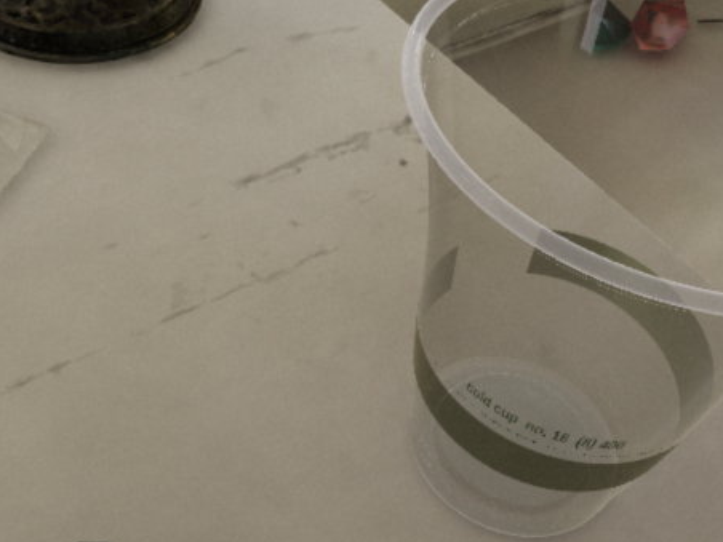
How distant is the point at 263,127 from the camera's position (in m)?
0.315

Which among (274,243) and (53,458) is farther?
(274,243)

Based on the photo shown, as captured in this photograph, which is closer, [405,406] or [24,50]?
[405,406]

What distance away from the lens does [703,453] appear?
0.825 feet

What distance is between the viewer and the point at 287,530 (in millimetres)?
219

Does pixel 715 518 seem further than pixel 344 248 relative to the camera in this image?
No

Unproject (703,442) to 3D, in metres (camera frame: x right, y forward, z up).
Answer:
(0.089, 0.254, -0.045)

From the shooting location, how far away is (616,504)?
237mm

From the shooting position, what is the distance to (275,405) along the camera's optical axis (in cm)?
24.2

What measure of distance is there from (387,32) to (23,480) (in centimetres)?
21.8

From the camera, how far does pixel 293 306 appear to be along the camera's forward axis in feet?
0.870

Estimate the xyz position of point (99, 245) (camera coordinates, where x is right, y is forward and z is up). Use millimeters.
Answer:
(-75, 270, 7)

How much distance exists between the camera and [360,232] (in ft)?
0.946

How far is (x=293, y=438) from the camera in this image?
236 millimetres

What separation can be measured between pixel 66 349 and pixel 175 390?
0.103 feet

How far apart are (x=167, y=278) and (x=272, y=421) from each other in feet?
0.180
